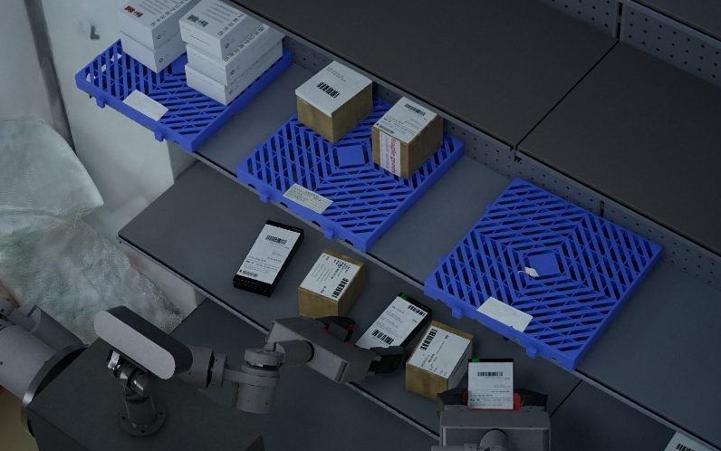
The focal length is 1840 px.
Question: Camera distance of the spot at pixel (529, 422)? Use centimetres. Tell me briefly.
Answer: Around 295 centimeters.

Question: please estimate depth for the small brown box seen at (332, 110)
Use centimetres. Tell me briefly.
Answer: Roughly 332 centimeters from the viewpoint.

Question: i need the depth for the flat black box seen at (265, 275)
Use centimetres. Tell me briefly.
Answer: Somewhere near 377 centimeters.

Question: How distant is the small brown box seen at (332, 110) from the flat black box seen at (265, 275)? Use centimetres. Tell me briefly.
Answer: Around 57 centimeters.

